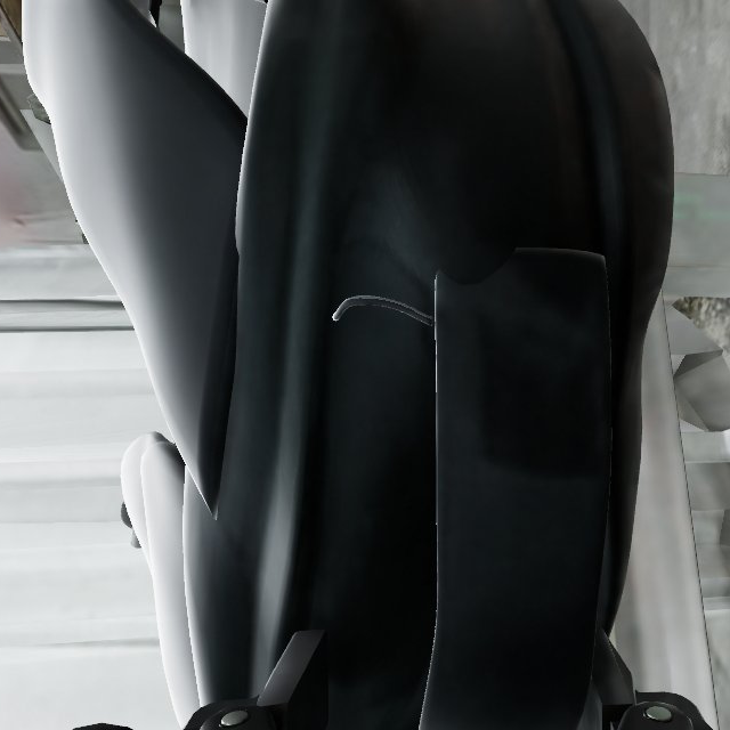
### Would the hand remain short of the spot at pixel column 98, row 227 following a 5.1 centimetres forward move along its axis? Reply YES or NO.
NO

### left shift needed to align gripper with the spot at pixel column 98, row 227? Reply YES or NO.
YES

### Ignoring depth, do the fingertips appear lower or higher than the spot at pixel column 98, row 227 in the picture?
lower

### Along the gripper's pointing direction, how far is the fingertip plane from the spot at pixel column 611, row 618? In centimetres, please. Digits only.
0.6

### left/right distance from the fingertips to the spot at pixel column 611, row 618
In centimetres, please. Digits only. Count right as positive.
+3.9

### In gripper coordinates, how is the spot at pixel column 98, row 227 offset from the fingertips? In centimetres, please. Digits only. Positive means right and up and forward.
-8.7, +10.2, +2.3

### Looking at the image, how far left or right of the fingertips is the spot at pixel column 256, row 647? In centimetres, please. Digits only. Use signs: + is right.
-4.5

